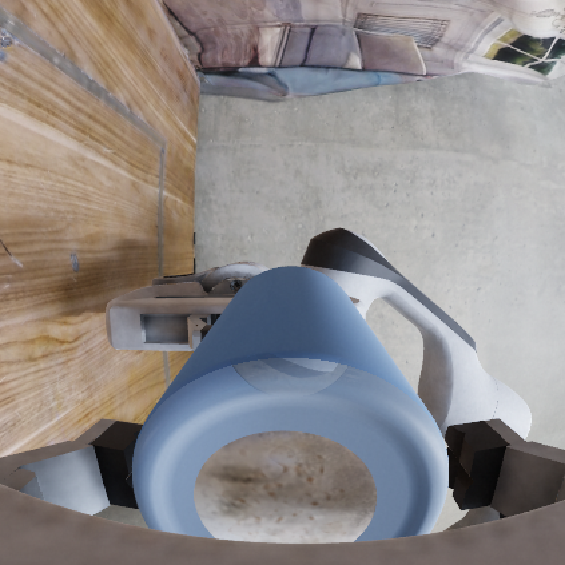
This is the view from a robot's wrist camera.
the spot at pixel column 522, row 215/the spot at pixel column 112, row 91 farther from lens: The spot at pixel column 522, row 215
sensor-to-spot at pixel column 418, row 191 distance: 823mm
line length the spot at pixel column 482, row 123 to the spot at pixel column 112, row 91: 909mm
